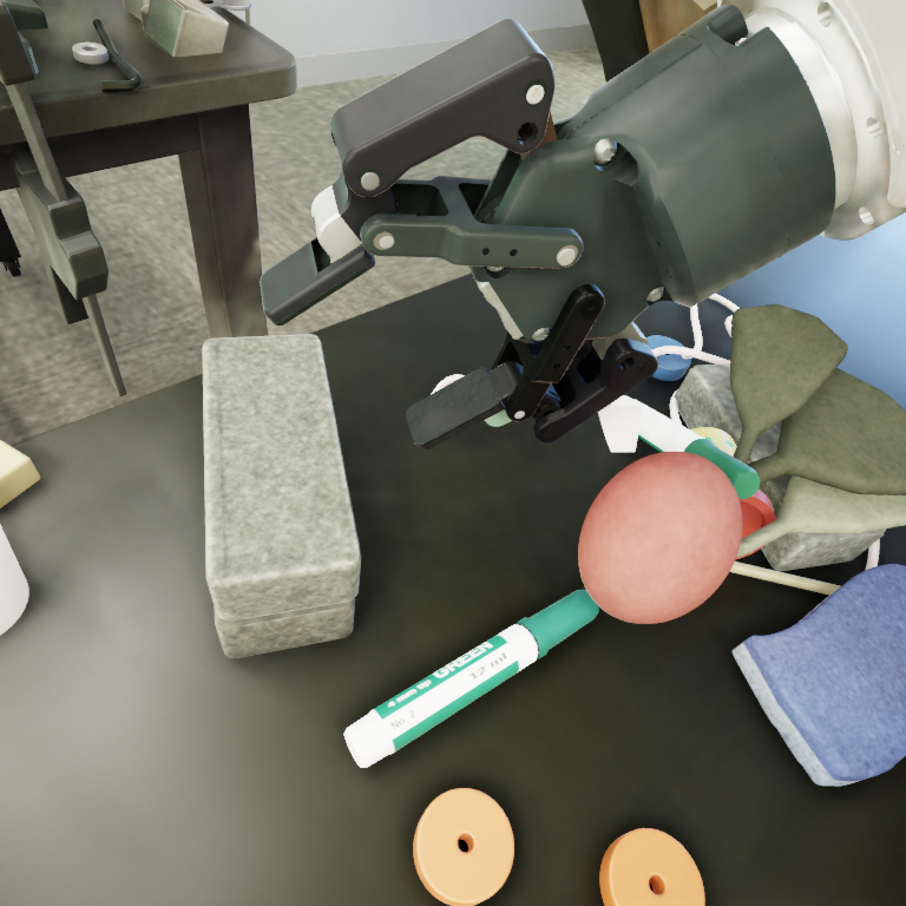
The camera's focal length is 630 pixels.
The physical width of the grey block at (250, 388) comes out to 5 centimetres.
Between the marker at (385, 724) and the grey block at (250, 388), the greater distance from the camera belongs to the grey block.
